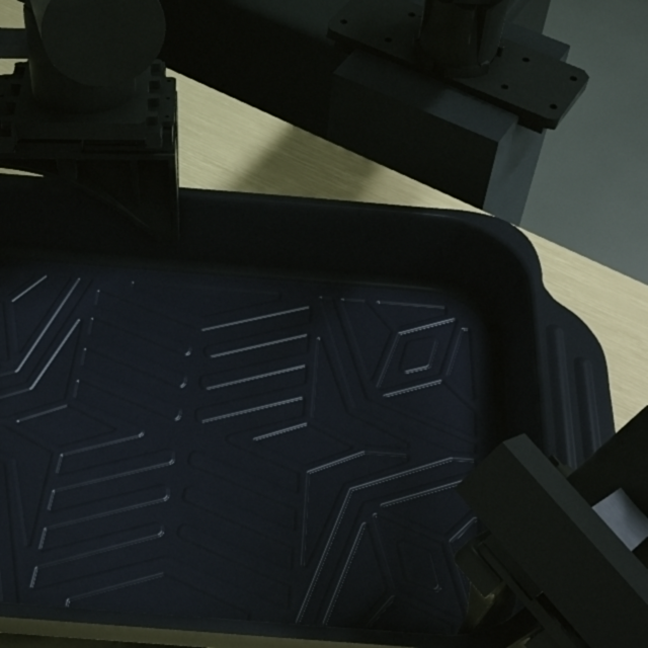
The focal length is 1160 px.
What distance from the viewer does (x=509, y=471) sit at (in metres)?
0.40

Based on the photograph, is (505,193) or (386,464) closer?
(386,464)

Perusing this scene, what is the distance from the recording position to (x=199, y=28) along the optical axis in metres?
1.14

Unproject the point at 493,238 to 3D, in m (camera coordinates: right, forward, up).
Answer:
(0.101, 0.691, 0.051)

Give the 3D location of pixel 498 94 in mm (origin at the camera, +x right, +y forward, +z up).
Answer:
(131, 867, 172)

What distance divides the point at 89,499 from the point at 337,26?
45.3cm

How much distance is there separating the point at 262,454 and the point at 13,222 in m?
0.22

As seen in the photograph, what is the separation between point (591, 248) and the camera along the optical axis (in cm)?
182.1

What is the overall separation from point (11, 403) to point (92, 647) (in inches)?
6.19

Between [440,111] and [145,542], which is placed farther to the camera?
[440,111]

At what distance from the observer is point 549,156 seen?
195.3cm

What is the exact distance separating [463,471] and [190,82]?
380mm

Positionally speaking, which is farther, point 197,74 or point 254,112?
point 197,74

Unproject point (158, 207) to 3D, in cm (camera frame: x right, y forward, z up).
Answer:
(-9.9, 69.2, 7.0)

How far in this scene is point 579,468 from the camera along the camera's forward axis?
18.76 inches

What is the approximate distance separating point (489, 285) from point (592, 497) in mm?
269

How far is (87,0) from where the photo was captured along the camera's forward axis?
519 millimetres

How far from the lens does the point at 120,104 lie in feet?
2.09

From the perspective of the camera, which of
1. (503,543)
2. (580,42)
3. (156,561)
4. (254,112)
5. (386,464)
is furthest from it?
(580,42)

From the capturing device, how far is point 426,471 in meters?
0.65

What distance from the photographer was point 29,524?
616mm

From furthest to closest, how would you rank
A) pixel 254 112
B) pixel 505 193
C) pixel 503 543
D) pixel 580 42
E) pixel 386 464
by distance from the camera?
pixel 580 42 → pixel 505 193 → pixel 254 112 → pixel 386 464 → pixel 503 543

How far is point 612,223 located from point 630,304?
115.0 centimetres
